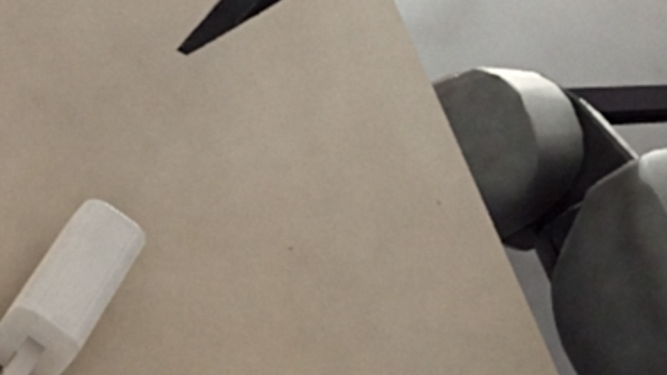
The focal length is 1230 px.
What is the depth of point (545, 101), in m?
0.673
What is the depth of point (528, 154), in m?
0.653
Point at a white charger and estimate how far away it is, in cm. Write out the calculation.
Location: (68, 271)
Opposite edges: (24, 285), (91, 329)
Apparent size = √((91 - 24)² + (329 - 285)²) = 80 px
Physical size ≈ 2.4 cm
Distance from the camera = focal length · physical size / apparent size = 1230 · 2.4 / 80 = 36.9 cm
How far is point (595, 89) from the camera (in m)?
1.596
